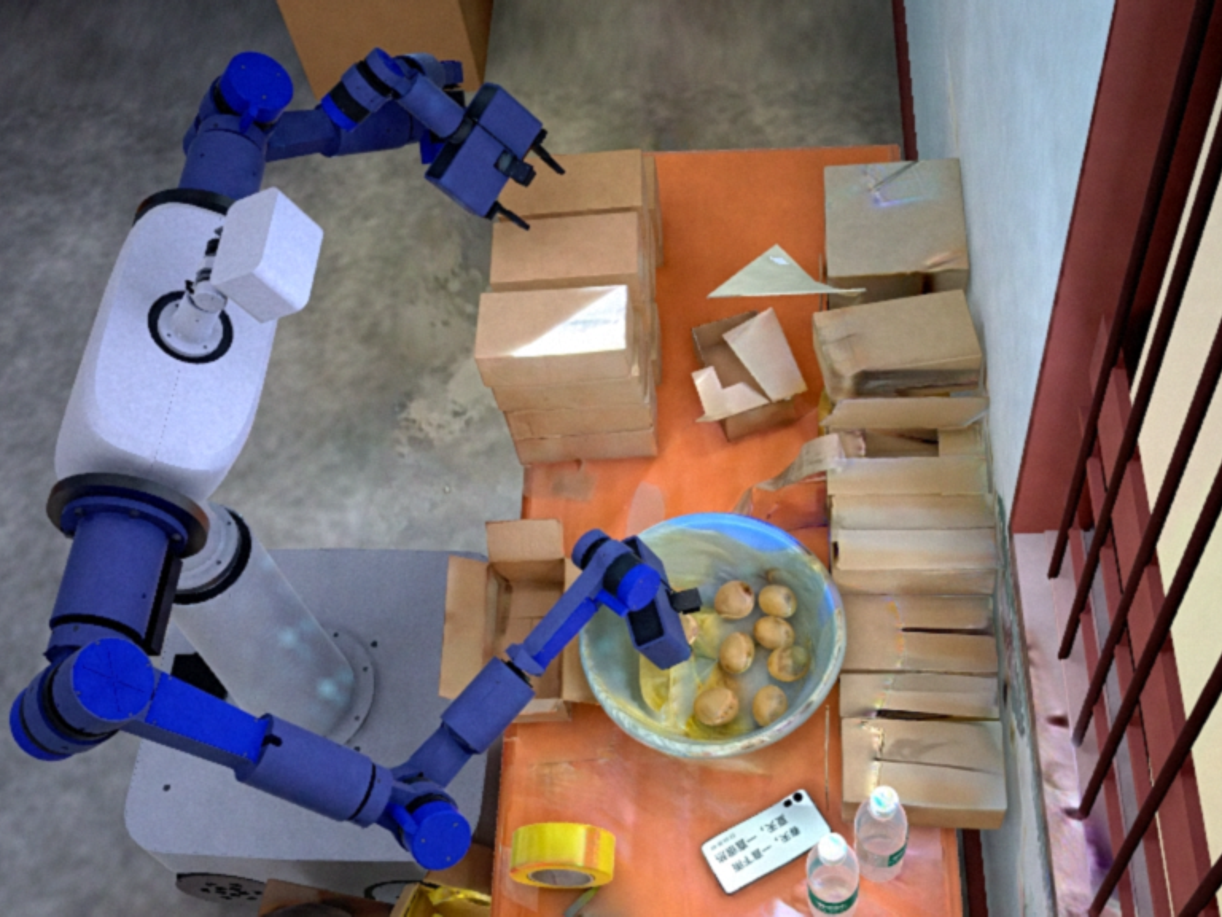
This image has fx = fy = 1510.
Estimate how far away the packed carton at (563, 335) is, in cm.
200.7
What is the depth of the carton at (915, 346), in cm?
199.5
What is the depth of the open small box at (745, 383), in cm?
237.3
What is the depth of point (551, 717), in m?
2.017
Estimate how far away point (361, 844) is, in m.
2.368
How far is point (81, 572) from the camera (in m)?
1.528
